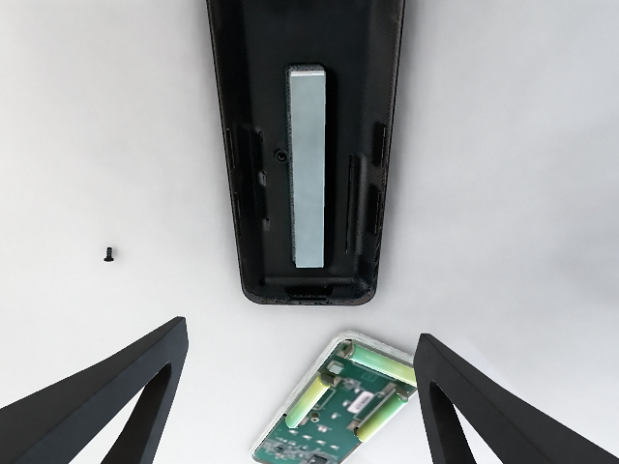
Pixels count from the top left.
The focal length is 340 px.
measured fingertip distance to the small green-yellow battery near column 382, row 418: 10.3 cm
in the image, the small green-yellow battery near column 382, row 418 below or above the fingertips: below
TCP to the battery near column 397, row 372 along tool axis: 3.2 cm
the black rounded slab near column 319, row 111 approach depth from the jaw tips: 3.6 cm
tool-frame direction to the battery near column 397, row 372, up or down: down
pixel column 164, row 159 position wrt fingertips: 5.6 cm left, 5.1 cm up and 4.2 cm forward
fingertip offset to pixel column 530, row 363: 11.6 cm right, 5.2 cm down and 4.1 cm forward
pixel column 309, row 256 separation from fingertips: 3.8 cm
